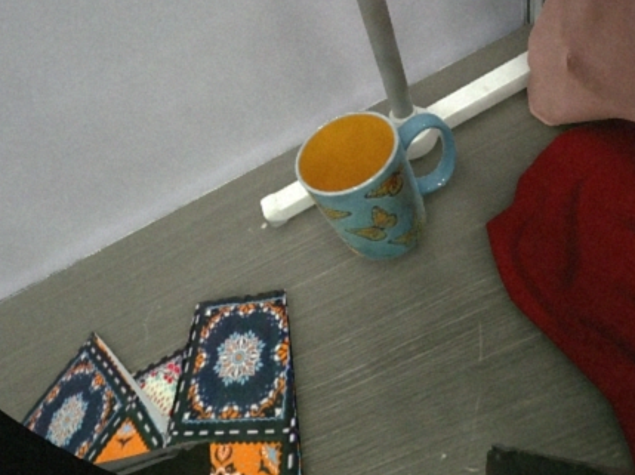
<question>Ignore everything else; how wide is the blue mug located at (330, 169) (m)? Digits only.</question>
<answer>0.122</answer>
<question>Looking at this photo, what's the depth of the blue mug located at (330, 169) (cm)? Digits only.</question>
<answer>34.8</answer>
